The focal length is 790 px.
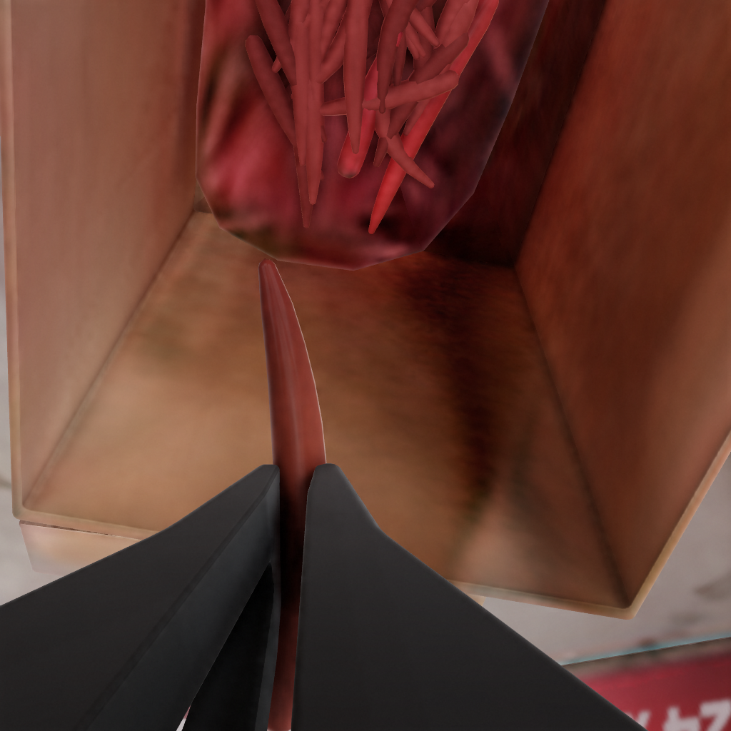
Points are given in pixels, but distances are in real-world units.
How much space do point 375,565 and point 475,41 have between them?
0.265 meters

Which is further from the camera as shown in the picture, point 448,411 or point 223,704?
point 448,411

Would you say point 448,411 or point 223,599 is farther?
point 448,411

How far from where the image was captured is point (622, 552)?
23.5cm

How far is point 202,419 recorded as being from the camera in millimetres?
263

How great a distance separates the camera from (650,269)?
25.3cm

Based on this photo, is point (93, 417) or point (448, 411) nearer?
point (93, 417)

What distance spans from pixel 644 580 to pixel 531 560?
32 mm

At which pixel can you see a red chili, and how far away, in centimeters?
(350, 164), 31.2 centimeters

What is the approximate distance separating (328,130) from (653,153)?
12.1cm

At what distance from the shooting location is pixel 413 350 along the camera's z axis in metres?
0.328

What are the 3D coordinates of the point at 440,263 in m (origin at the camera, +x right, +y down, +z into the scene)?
(0.039, -0.053, 0.410)

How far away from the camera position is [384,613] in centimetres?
5.6

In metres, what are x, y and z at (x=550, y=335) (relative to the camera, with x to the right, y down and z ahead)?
(0.079, -0.013, 0.339)

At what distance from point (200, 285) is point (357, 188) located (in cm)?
7.9

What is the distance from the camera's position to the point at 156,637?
53mm

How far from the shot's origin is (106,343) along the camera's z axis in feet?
0.907

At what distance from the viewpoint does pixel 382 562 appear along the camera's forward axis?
0.067 m
